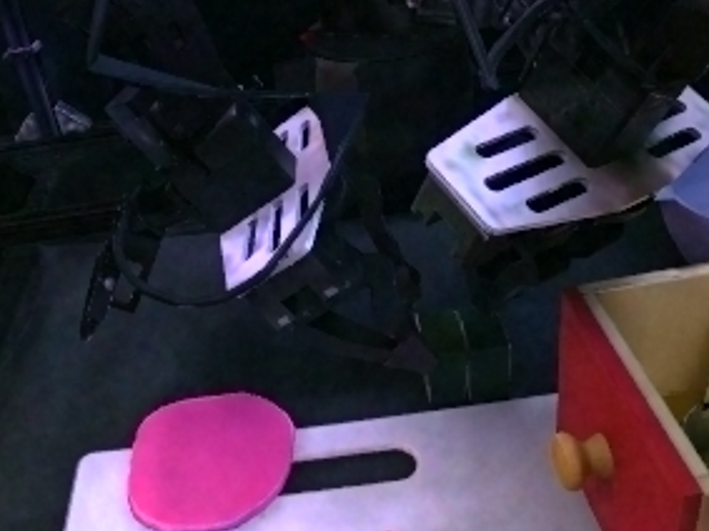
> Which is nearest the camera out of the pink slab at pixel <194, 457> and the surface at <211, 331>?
The pink slab at pixel <194, 457>
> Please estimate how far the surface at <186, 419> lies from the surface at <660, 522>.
Roughly 24.1 cm
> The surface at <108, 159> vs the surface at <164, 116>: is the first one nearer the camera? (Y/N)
N
